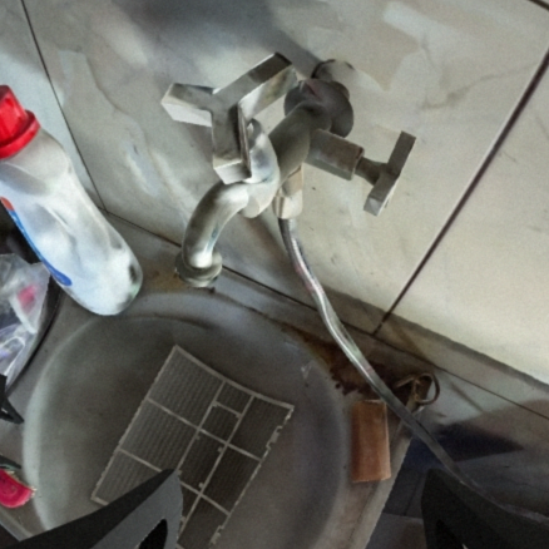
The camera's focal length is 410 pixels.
- the tap top handle at (227,146) axial distance ahead of gripper: 2.6 inches
- distance from fingertips to the wall tap at (281,158): 6.6 inches
- the tap side handle at (386,179) forward offset from the fingertips along the tool axis: 5.8 inches
- gripper line-up move for the tap top handle at (227,146): Left: 1.1 inches, up: 3.7 inches
